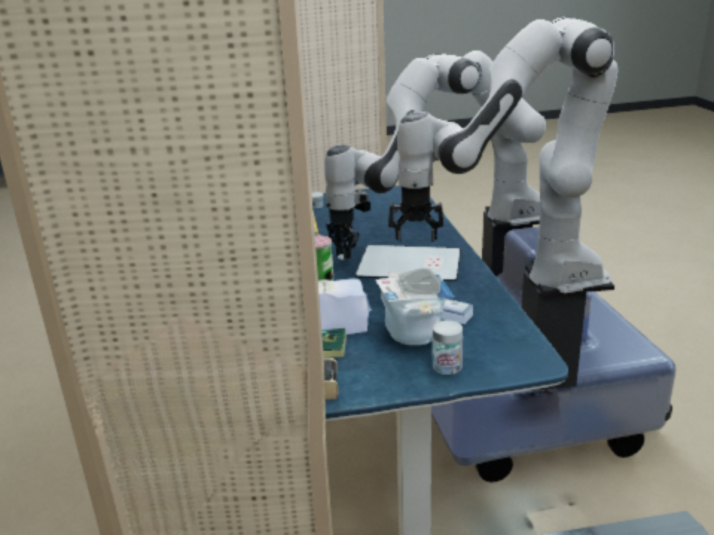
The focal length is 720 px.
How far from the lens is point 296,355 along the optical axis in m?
1.463

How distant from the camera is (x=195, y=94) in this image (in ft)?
4.017

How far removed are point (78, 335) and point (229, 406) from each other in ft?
1.111

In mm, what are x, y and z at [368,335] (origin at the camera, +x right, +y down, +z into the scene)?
(29, 174, 1845)

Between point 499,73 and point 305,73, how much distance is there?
1320 mm

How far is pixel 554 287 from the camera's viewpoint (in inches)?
79.23

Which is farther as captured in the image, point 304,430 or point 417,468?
point 417,468

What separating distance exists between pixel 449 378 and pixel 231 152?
74.4 centimetres

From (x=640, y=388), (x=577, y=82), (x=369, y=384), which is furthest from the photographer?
(x=640, y=388)

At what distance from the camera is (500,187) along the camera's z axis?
2.443 metres

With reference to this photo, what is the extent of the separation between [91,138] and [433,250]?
4.149ft

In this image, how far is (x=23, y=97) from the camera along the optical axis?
4.003 ft

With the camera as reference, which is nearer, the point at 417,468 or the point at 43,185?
the point at 43,185

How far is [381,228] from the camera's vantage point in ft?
8.156

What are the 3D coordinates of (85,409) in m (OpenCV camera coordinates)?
(-0.564, 0.295, 1.484)

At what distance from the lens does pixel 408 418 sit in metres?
1.809

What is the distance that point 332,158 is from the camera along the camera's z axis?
204.7cm
